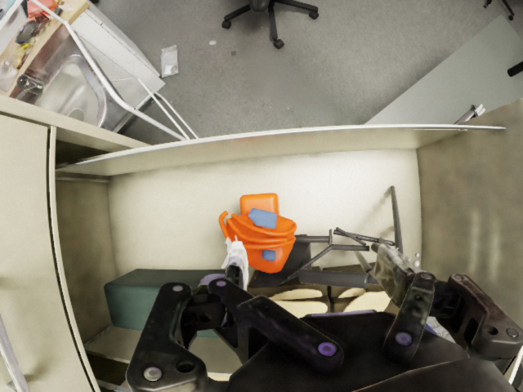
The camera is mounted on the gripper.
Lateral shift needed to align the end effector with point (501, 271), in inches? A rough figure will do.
It's 10 in right.
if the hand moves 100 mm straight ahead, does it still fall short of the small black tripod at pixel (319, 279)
no
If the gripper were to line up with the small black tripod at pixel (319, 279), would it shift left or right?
It's right for the small black tripod at pixel (319, 279).
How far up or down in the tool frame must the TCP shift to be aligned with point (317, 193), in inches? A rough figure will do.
For the arm to point straight at point (317, 193), its up/down shift in the gripper's frame is 1 in down.
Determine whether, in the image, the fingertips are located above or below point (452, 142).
In the image, the fingertips are below point (452, 142).
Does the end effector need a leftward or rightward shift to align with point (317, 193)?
Right, that's it.
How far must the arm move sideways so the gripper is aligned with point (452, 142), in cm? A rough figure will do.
26 cm right, approximately.
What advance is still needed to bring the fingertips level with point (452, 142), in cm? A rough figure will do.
About 17 cm.
